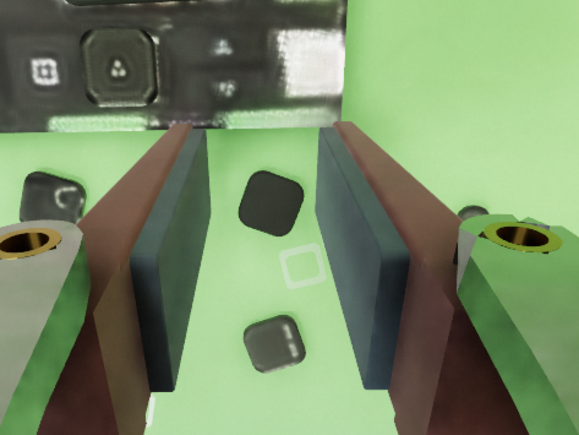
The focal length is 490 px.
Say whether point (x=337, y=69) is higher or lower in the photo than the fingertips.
higher
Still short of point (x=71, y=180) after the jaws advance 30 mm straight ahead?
no
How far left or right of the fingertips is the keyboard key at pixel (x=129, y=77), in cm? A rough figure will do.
3 cm to the left
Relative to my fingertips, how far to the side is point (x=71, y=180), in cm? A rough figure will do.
5 cm to the left
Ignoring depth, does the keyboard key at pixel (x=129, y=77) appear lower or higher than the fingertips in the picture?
higher
